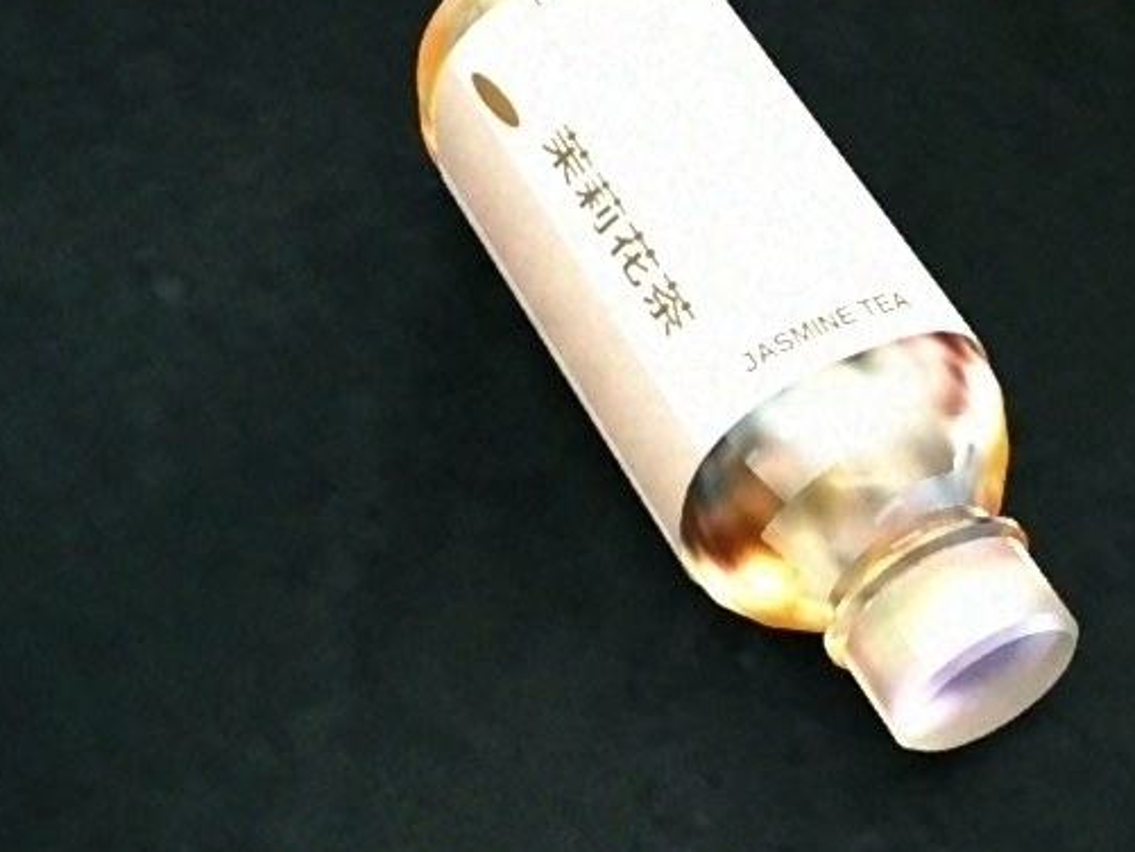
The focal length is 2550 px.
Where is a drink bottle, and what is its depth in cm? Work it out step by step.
Location: (762, 476)
Edge pixels: (568, 382), (862, 185)
Size in pixels = sqrt((862 - 568)^2 + (382 - 185)^2) = 354 px
True size ≈ 6.8 cm
Depth = focal length * true size / size in pixels = 2550 * 6.8 / 354 = 49.0 cm
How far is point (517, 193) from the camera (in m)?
0.49
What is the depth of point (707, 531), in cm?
46.5
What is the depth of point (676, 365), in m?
0.46
